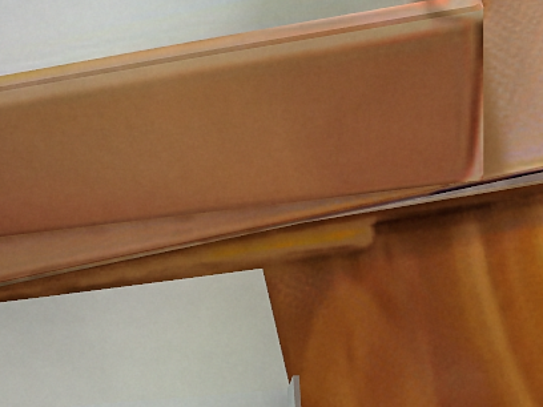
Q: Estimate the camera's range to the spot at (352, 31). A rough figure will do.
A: 15 centimeters
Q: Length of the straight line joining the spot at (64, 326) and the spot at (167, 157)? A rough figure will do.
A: 6 centimeters
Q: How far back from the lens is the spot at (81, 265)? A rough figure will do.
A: 21 centimeters
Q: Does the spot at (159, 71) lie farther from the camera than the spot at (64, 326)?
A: no
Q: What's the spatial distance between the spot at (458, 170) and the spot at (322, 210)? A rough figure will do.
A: 4 centimeters
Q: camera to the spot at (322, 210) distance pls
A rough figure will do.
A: 19 centimeters
